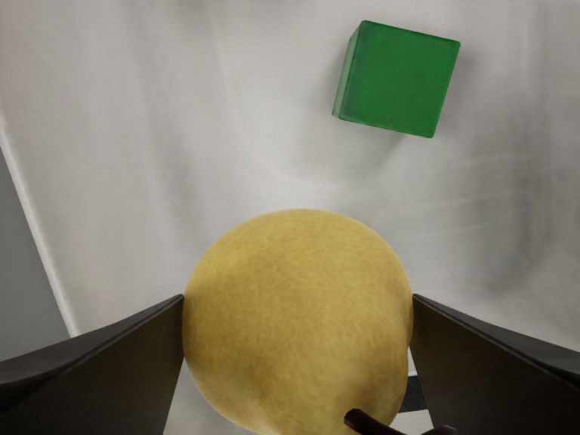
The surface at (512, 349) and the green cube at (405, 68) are 119 millimetres apart.
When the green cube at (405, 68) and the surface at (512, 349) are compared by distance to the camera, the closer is the surface at (512, 349).
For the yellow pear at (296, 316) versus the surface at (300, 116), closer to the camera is the yellow pear at (296, 316).
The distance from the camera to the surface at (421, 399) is 1148 millimetres.
